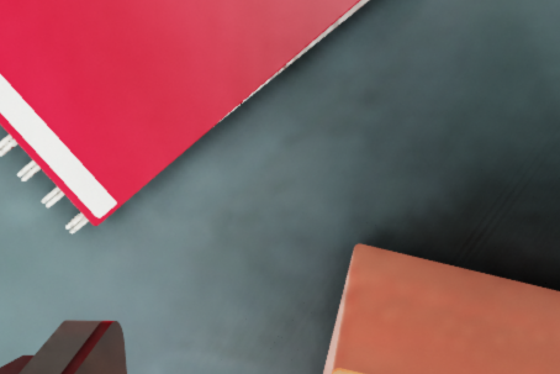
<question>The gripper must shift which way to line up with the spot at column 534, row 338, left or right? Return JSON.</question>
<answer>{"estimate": "right"}</answer>
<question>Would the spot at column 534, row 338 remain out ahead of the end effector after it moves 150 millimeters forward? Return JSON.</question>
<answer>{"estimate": false}</answer>
